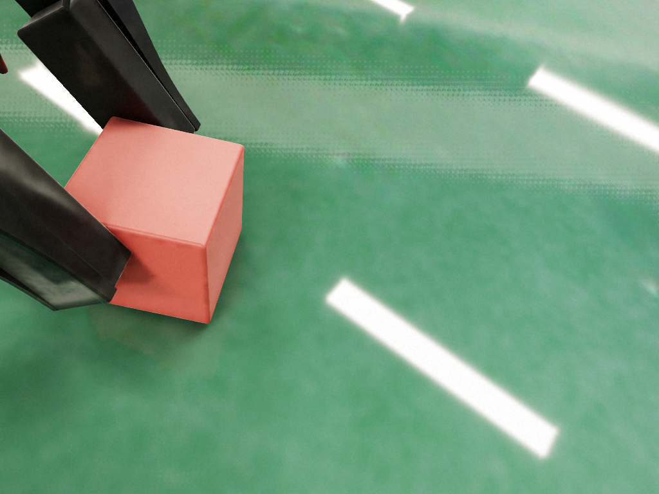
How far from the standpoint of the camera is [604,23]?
29.3 centimetres

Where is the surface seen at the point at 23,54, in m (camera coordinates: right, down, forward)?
(-0.118, -0.074, 0.198)

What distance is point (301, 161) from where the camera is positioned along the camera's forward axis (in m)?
0.186

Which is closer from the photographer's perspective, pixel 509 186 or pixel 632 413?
pixel 632 413

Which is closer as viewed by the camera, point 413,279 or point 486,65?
point 413,279

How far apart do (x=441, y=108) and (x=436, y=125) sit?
1.3 cm

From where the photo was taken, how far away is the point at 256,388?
0.133m

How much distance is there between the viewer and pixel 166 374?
0.131 metres

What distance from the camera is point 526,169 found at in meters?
0.203

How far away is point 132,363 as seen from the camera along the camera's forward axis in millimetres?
131

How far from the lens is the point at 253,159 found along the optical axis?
18.3cm

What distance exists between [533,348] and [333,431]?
66 mm

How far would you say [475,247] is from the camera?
0.174 metres

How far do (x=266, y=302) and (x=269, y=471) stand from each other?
0.151ft

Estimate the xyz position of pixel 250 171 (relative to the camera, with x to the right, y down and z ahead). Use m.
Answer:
(-0.027, -0.026, 0.179)

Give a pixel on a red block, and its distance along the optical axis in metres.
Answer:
[185, 231], 0.115 metres

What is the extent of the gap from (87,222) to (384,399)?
8.4cm

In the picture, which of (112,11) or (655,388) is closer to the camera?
(112,11)
